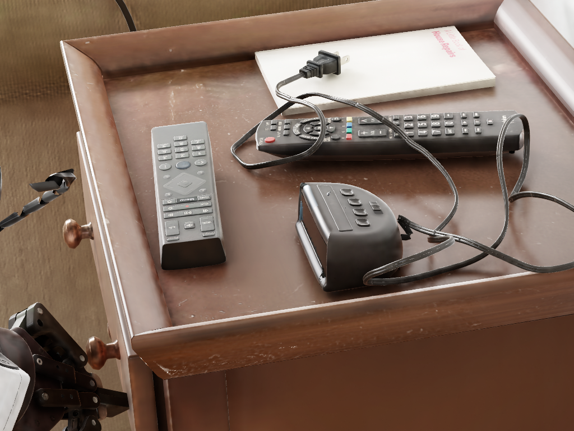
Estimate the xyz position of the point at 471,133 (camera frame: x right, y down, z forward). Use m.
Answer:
(0.143, -0.063, 1.320)

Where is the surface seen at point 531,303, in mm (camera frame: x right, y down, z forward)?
(165, 60, 1148)

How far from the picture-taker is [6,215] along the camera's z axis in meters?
1.88

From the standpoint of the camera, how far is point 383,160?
134.6cm

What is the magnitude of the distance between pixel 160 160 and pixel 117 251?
0.475 ft

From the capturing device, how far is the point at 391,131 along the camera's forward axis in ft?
4.38

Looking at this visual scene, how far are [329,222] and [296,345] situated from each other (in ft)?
0.32

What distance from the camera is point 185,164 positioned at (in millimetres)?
1302

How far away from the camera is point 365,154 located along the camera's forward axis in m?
1.33

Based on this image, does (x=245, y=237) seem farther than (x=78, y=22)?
No

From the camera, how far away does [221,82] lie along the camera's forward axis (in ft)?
4.90

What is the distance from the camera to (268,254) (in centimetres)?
122.7

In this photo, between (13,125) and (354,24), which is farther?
(13,125)

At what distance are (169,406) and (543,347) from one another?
26.7 centimetres

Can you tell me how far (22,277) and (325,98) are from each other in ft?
2.13

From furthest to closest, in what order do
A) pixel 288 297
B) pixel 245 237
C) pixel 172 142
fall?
pixel 172 142, pixel 245 237, pixel 288 297

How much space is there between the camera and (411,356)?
46.51 inches
